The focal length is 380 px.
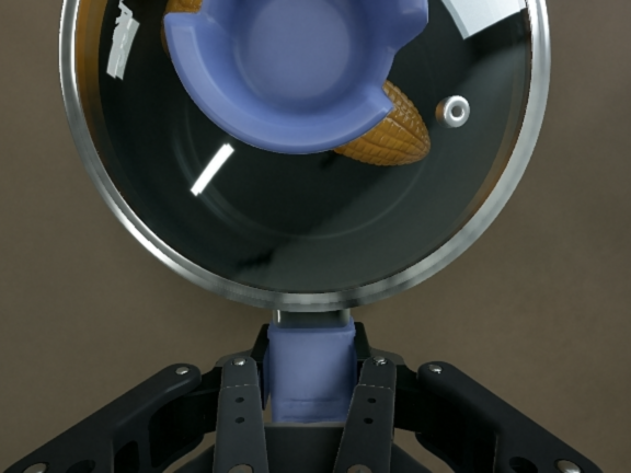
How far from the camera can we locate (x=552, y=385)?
244 mm

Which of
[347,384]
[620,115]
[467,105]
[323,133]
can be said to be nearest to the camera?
[323,133]

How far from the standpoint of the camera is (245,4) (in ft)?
0.33

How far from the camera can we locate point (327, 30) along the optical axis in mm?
103

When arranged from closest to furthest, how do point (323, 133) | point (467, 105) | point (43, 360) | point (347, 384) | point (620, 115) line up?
point (323, 133)
point (467, 105)
point (347, 384)
point (620, 115)
point (43, 360)

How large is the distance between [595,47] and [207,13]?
0.22 metres

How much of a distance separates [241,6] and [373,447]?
0.379ft

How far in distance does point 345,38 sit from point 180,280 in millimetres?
178

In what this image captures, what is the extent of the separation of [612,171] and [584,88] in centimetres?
5.2

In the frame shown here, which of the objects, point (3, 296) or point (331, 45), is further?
point (3, 296)

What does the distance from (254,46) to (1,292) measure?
0.23 metres

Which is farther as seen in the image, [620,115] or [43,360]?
[43,360]

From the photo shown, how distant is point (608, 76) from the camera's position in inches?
8.33

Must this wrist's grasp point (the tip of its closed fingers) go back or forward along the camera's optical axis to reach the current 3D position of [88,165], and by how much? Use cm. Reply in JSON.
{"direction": "back", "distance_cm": 4.3}

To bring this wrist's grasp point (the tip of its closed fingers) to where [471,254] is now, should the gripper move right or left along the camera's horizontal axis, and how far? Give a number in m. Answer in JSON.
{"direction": "right", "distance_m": 0.097}

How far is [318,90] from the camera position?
0.347 ft

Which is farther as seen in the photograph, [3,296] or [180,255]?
[3,296]

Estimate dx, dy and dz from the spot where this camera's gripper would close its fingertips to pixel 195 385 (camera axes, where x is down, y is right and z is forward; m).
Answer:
(-0.001, -0.039, -0.054)

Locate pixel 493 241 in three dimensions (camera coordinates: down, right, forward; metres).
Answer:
(0.003, 0.109, 0.228)

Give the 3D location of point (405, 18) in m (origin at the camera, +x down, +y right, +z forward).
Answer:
(-0.050, 0.021, 0.086)

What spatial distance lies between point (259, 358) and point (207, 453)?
0.05 metres

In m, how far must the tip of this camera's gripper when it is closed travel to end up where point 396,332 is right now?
0.08

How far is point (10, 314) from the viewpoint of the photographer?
23.7 centimetres

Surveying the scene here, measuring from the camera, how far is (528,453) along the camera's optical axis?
0.09 metres

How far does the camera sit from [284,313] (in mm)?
160

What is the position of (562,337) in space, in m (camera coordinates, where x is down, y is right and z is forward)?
(0.065, 0.158, 0.238)

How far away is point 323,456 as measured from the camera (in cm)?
9.3
